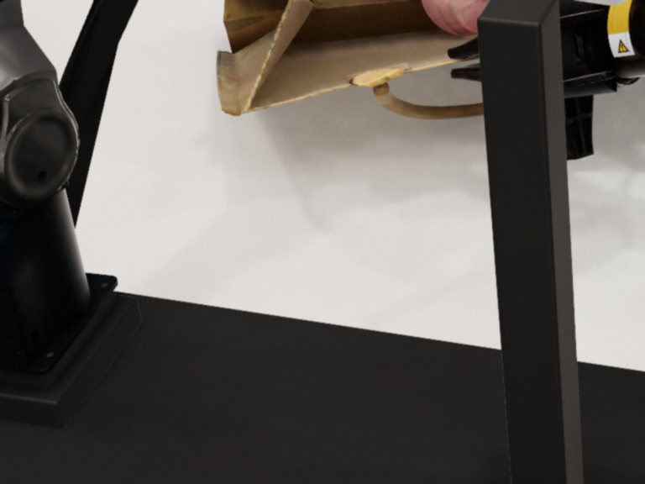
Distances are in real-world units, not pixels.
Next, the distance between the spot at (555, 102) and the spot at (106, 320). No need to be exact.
Roughly 0.4 m
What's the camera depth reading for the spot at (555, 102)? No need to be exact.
Roughly 1.0 m
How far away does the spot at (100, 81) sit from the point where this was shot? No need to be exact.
Roughly 1.3 m
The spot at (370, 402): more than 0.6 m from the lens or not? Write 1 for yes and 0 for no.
1
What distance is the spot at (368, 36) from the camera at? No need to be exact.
Roughly 1.7 m
